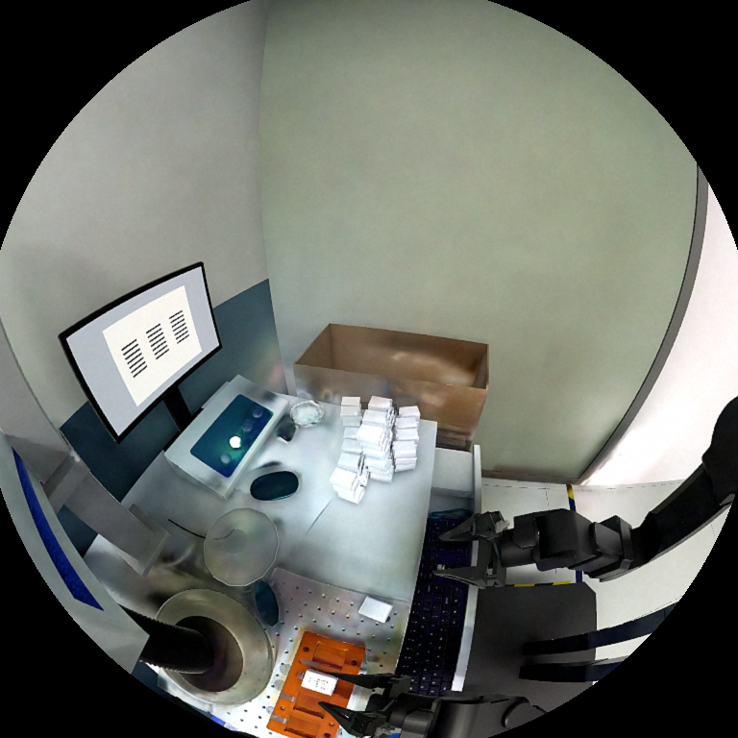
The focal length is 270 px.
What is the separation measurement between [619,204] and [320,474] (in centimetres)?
125.4

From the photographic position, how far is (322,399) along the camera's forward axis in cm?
82.0

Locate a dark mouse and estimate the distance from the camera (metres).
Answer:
[282,482], 0.499 metres

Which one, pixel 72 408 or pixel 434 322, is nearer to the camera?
pixel 72 408

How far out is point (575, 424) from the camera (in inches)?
39.38

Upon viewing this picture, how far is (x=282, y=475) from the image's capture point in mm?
515

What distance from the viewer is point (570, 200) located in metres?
0.568

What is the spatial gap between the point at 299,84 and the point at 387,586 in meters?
1.459

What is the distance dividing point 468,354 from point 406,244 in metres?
0.451

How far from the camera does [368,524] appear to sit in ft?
1.529

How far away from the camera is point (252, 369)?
3.410 ft

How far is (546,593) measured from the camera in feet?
1.893

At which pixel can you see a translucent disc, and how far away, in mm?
(248, 538), 387 mm

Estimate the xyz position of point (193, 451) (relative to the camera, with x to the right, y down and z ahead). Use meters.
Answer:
(-0.411, 0.193, 0.513)

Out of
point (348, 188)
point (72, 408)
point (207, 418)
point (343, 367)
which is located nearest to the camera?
point (72, 408)

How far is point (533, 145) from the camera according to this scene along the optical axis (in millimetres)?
512

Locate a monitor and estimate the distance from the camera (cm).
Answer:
[110, 370], 35.1 cm

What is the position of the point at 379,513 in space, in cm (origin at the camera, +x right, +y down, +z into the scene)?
(2.0, 29.3, 48.6)

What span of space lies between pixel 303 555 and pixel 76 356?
0.561 m

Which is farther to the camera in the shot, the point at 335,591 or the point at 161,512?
the point at 161,512
